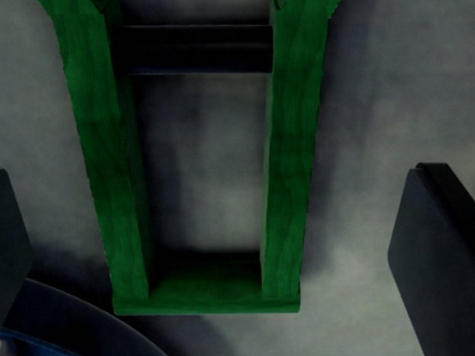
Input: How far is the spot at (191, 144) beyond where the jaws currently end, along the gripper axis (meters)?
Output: It's 0.022 meters.
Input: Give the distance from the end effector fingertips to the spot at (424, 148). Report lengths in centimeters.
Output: Around 7.0 centimeters, I'd say.
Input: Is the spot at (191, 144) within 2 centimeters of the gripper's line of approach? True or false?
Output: true
